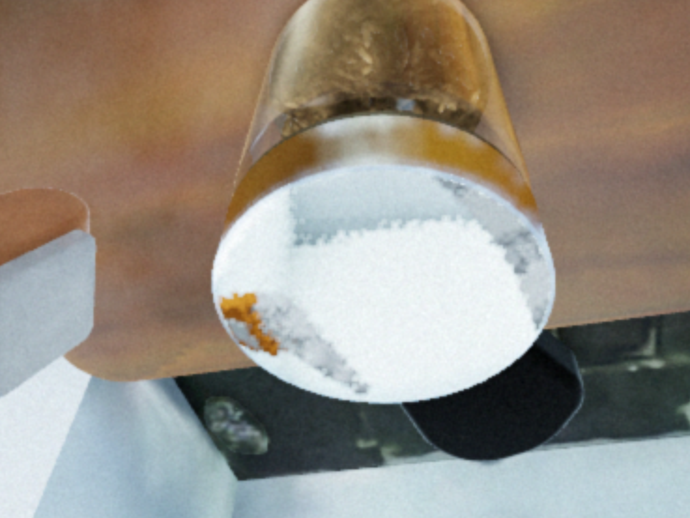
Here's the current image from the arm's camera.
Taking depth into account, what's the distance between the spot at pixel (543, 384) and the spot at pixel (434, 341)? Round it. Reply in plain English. 1.29 metres or so.
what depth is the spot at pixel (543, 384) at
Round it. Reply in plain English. Estimated at 1.36 metres.
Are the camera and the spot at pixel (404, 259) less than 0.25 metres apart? Yes
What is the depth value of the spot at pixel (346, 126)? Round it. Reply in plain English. Roughly 0.14 metres.
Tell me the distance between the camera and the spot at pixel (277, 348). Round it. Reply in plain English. Roughly 0.16 metres from the viewpoint.
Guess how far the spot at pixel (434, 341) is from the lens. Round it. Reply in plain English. I'd estimate 0.16 metres.
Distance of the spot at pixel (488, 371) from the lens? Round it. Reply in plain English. The camera is 0.16 metres from the spot at pixel (488, 371).
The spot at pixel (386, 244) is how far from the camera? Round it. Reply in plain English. The depth is 0.14 metres.
